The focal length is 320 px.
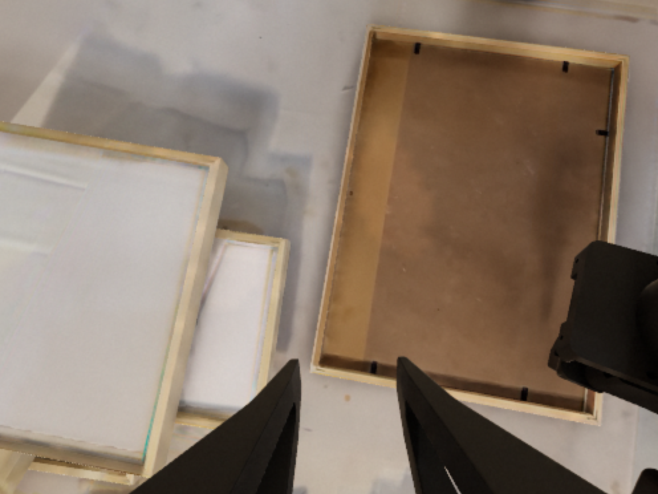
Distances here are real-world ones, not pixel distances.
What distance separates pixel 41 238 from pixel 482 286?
0.34 meters

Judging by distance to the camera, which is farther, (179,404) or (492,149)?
(492,149)

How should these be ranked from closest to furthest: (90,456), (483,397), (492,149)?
(90,456), (483,397), (492,149)

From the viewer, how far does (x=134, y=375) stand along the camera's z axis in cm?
20.8

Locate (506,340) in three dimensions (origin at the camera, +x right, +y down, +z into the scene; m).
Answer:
(0.145, 0.077, 0.252)

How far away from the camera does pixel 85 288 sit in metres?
0.22

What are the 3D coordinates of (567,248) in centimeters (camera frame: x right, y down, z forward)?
(19.9, 0.3, 26.3)

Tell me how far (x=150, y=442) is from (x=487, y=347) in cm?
25.4

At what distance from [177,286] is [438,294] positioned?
7.95 inches

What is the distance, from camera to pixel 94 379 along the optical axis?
0.682 ft

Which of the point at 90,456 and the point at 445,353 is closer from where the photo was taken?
the point at 90,456

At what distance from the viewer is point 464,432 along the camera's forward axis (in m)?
0.06

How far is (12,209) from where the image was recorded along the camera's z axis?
0.756 feet

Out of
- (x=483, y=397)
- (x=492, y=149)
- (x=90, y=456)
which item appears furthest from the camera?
(x=492, y=149)

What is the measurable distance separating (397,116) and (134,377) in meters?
0.29

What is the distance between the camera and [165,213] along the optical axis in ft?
0.75

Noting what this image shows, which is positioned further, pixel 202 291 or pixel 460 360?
pixel 460 360

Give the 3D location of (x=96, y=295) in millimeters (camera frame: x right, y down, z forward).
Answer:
(-162, 35, 218)

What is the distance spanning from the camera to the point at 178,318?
0.690 feet

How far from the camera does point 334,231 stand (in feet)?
0.87

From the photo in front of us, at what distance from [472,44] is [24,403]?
444mm

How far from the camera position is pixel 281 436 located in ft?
0.31

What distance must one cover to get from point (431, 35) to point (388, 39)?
0.126 ft
